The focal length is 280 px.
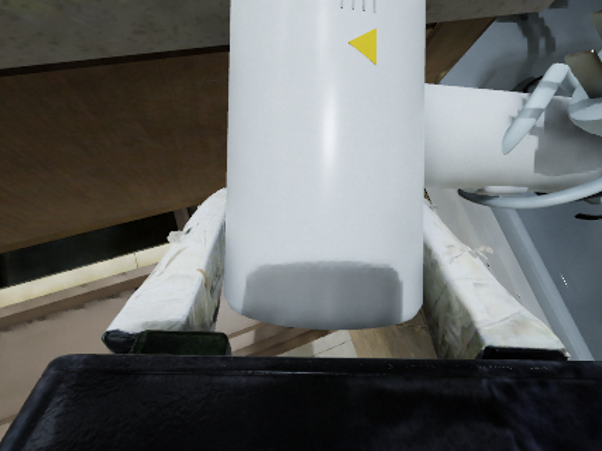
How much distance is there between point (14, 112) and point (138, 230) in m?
0.54

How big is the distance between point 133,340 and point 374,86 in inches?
3.40

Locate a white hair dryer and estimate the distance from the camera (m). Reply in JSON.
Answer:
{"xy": [346, 157], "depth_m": 0.074}

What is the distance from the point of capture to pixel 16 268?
62.6 cm

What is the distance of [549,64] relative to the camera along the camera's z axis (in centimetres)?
64.1

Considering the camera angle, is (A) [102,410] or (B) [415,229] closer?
(A) [102,410]

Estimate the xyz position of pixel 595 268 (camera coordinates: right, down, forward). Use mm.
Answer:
(865, 126, 855)

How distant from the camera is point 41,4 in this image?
12.2 centimetres

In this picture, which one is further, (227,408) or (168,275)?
(168,275)

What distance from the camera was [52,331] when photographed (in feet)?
1.91

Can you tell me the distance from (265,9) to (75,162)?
29.3 centimetres

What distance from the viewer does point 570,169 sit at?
0.359 ft

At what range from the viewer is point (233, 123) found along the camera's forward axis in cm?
9.0

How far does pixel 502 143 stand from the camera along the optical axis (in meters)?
0.10

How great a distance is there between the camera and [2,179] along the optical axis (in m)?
0.27

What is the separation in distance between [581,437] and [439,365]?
0.02m

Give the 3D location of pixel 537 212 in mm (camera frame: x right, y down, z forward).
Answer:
(768, -43, 941)

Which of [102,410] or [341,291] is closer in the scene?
[102,410]
